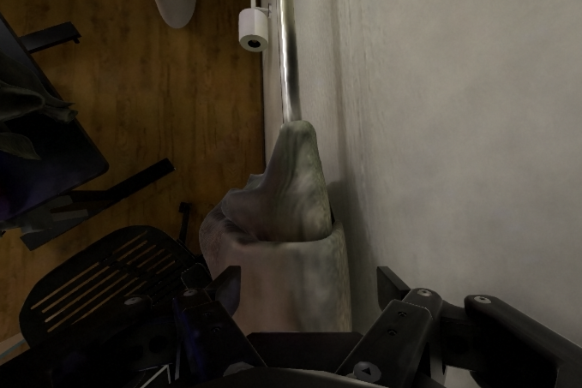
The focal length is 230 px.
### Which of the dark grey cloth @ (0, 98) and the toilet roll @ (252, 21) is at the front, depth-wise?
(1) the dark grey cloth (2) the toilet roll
1

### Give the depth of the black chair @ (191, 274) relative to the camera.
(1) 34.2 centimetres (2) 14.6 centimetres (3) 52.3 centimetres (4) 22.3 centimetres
3

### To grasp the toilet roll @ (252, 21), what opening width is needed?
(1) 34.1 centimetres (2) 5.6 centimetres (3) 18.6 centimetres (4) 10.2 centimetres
4

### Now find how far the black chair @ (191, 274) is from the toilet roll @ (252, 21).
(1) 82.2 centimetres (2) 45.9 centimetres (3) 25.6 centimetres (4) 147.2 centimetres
1

